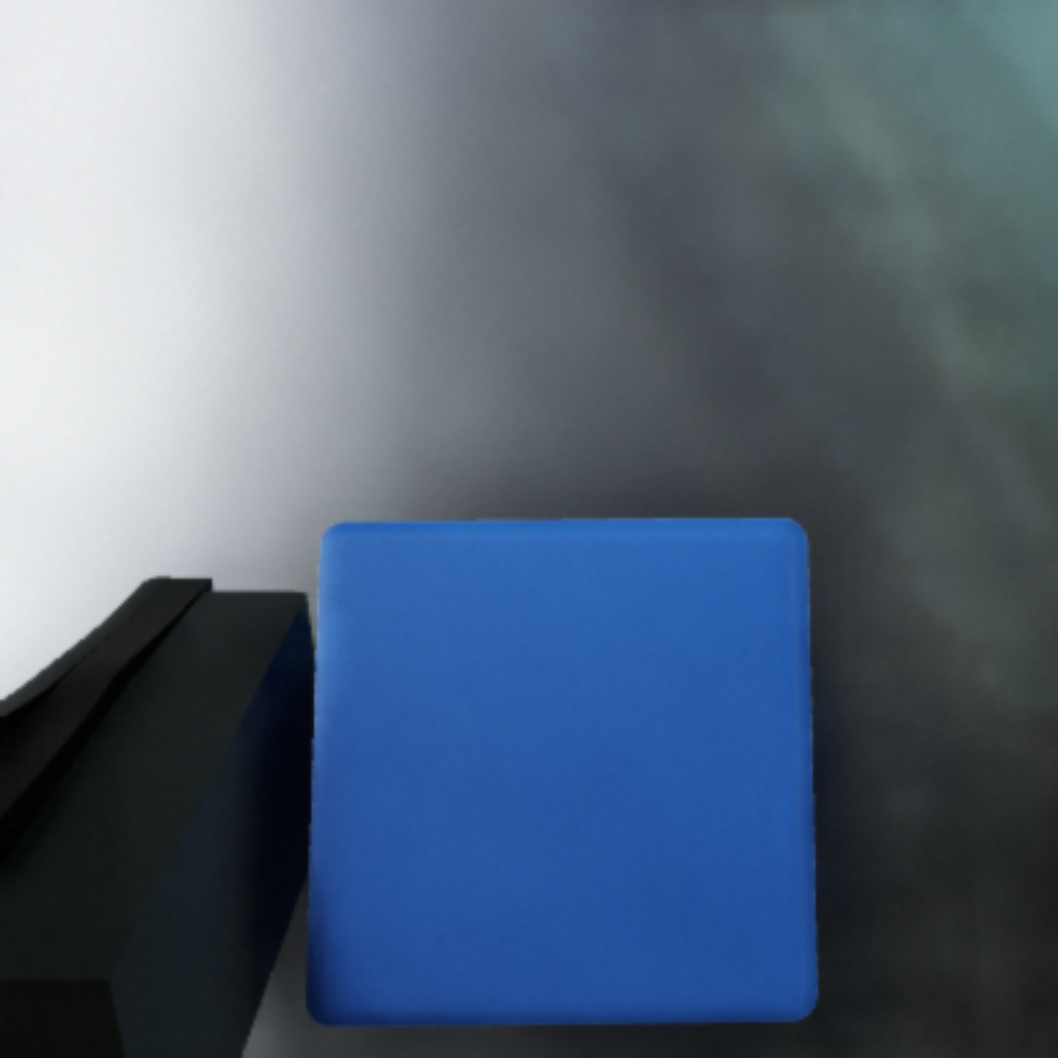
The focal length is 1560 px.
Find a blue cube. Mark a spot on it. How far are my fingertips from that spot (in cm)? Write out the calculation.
Where the fingertips would meet: at (739, 643), depth ≈ 13.4 cm
Blue cube: at (632, 742), depth ≈ 10.5 cm
Forward = object depth - fingertip depth = 10.5 - 13.4 = -2.9 cm
Right of the fingertips ≈ -0.8 cm
Down from the fingertips ≈ 0.4 cm
Straight-line distance = √(forward² + right² + down²) = √((-2.9)² + (-0.8)² + 0.4²) = 3.0 cm
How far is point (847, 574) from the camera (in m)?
0.14
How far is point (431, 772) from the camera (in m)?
0.10
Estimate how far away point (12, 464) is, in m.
0.14
